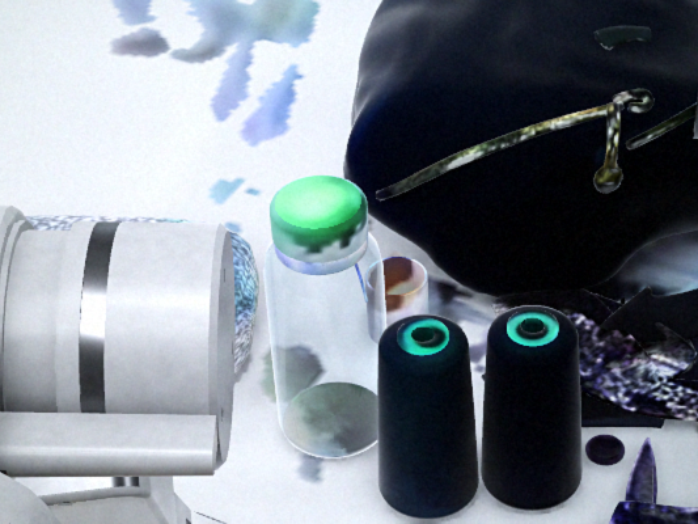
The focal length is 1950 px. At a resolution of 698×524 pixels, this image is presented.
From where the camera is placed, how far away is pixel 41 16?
1.511 meters

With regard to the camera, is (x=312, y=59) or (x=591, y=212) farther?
(x=312, y=59)

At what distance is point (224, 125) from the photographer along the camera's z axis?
4.541 ft

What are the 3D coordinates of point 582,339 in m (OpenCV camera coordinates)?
(0.140, 0.047, 1.170)

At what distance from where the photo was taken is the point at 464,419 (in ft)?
3.416

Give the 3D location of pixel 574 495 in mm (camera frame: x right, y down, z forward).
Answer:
(126, 130, 1087)

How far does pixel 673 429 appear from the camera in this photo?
3.687 feet

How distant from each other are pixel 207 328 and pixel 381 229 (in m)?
0.799

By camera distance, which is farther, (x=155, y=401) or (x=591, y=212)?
(x=591, y=212)

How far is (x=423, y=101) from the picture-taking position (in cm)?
116.7

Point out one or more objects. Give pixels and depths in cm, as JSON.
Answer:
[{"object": "dark button", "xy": [604, 453], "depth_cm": 110.5}, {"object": "black thread spool", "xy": [516, 446], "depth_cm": 104.7}, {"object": "green lid", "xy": [311, 202], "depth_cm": 103.8}, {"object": "clear bottle", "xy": [313, 362], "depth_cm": 106.8}]

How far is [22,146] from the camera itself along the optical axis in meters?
1.377

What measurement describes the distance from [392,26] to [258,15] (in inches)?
10.43

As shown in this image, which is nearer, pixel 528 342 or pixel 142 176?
pixel 528 342

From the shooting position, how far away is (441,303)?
4.006 feet

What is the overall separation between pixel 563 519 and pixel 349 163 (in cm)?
25.4

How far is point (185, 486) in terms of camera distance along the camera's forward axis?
1109 millimetres

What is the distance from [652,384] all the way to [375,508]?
18.4cm
